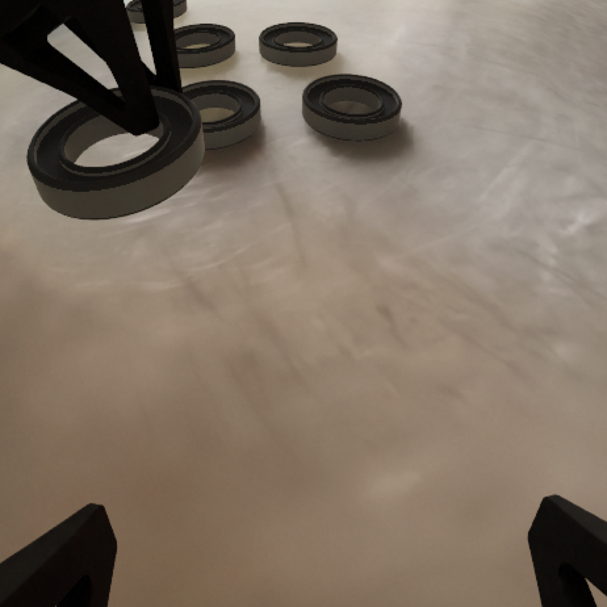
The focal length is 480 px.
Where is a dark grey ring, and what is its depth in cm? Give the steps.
Position in the image: (348, 84)
Edges: (302, 103), (400, 111)
Size in pixels = sqrt((400 - 302)^2 + (111 - 103)^2) = 98 px
True size: about 7.0 cm
Depth = focal length * true size / size in pixels = 480 * 7.0 / 98 = 34.3 cm
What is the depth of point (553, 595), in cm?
6.7
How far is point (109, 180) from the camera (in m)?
0.16
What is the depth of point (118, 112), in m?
0.18
